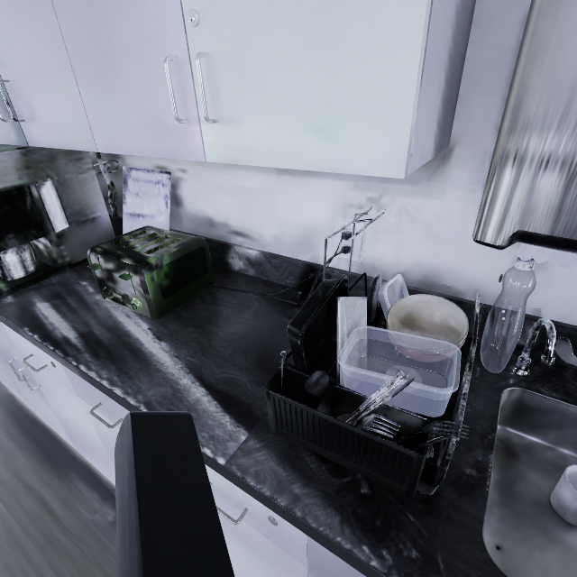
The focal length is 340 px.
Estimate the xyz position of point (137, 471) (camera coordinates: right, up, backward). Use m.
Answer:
(-0.069, -0.084, -0.153)

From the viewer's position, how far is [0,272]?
115.0cm

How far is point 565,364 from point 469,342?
204 millimetres

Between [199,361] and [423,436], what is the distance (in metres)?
0.544

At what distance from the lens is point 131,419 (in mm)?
177

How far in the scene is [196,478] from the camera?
0.163 metres

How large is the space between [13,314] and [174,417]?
3.889ft

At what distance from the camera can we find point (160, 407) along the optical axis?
0.719 metres

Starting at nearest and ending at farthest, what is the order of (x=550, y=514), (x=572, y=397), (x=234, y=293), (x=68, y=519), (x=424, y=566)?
(x=424, y=566) → (x=550, y=514) → (x=572, y=397) → (x=234, y=293) → (x=68, y=519)

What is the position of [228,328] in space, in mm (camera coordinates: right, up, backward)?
(-170, -113, -950)

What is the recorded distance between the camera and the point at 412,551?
0.478m

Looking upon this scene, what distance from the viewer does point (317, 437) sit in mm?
534

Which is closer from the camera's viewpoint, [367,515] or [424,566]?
[424,566]

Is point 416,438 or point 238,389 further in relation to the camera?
point 238,389

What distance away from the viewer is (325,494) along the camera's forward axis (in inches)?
21.66

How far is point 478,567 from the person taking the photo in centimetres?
45.9

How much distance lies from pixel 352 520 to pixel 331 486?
0.192ft

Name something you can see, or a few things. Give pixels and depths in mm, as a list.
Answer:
- black serving spoon (321, 380): 535 mm
- clear plastic bottle (494, 352): 730 mm
